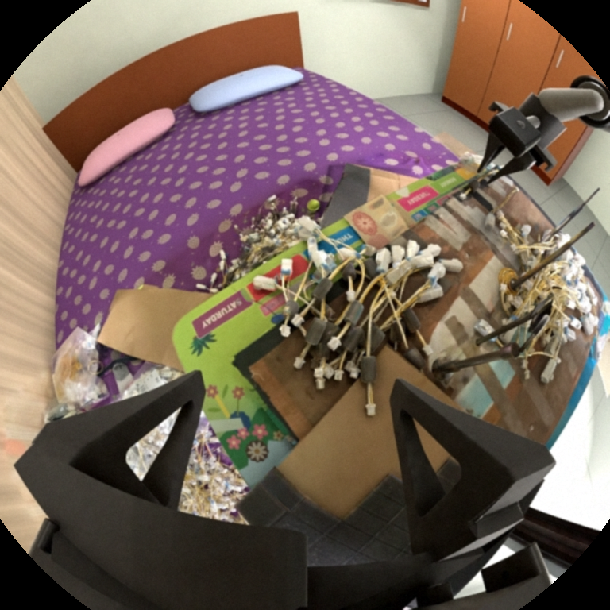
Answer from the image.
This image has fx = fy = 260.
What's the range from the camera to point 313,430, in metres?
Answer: Around 0.185m.
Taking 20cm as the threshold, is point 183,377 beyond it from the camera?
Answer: No.
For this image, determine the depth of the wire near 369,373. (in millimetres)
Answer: Around 181mm.
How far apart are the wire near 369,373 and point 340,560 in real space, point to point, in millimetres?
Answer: Around 169mm.
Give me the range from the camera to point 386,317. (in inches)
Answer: Around 8.7in.
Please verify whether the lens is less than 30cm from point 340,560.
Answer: Yes.
